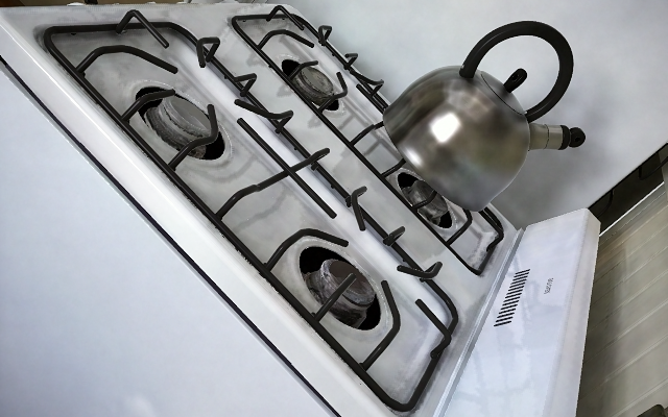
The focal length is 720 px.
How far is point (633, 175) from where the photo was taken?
1417 millimetres

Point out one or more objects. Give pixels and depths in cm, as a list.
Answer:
- black stove grate (275, 259): 60.2 cm
- silver kettle (462, 139): 88.2 cm

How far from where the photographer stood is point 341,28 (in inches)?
48.19

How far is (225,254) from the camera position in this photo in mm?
589

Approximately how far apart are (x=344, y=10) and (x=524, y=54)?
0.306m

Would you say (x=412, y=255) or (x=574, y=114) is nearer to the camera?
(x=412, y=255)

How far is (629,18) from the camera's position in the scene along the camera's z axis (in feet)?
3.450

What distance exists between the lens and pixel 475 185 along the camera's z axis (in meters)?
0.910

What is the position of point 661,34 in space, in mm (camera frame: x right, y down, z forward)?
(471, -250, 1042)

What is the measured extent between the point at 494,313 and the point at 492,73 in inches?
19.29

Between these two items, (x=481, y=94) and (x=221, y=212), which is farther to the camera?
(x=481, y=94)

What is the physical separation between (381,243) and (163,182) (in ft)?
0.951

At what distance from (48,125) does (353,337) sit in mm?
325

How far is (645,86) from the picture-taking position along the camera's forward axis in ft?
3.506

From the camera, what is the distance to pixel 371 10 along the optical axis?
1196 mm

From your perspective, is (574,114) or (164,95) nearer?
(164,95)

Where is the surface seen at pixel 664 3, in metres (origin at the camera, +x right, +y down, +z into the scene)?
(0.470, -0.292, 1.029)

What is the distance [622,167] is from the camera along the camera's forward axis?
111.3 centimetres
